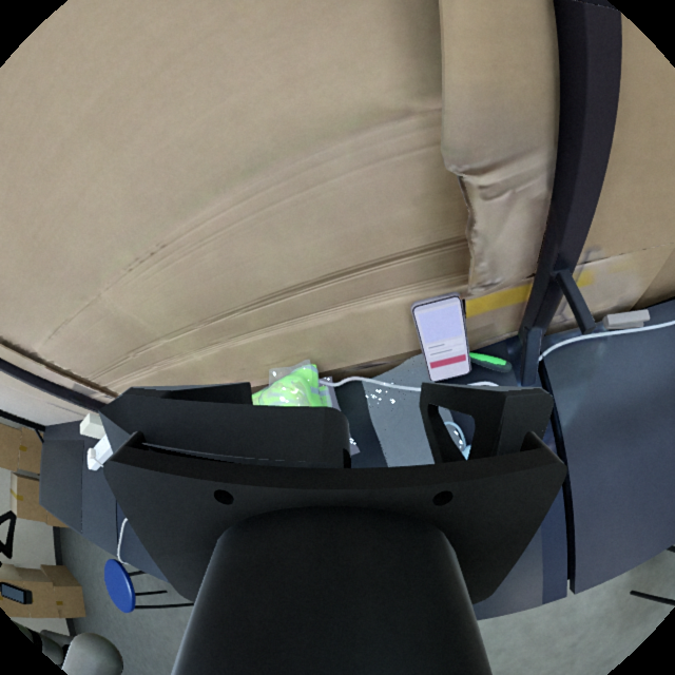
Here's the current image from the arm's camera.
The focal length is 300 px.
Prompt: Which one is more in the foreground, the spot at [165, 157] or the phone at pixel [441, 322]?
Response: the spot at [165, 157]

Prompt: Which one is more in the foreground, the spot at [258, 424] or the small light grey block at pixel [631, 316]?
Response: the spot at [258, 424]

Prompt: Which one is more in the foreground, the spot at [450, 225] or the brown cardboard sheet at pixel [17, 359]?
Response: the spot at [450, 225]

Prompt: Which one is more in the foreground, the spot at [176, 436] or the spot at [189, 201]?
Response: the spot at [176, 436]

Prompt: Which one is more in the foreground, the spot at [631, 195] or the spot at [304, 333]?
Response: the spot at [631, 195]

